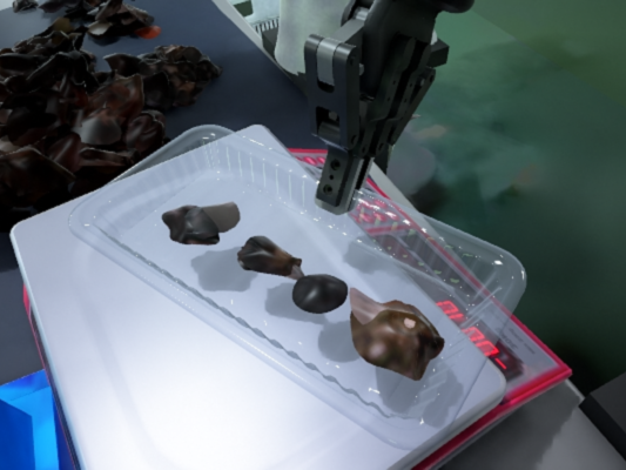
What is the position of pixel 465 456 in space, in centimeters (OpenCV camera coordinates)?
(11.0, 15.9, 36.8)

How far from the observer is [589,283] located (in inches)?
53.18

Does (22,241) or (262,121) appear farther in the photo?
(262,121)

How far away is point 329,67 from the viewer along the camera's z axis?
241mm

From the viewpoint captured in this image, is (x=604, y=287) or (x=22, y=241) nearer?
(x=22, y=241)

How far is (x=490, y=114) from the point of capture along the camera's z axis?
183.6 centimetres

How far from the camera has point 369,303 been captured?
0.272 metres

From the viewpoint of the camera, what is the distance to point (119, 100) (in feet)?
1.662

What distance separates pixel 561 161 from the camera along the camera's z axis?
1.661 metres

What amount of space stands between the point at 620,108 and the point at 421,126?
0.716 m

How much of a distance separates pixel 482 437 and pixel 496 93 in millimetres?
1777

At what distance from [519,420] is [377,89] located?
26.9cm

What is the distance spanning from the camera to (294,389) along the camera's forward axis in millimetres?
291

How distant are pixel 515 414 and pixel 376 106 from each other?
0.260 metres

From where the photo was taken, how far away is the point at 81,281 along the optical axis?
347 mm

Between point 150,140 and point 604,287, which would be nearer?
point 150,140

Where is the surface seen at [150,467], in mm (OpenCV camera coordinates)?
(-85, 121, 266)
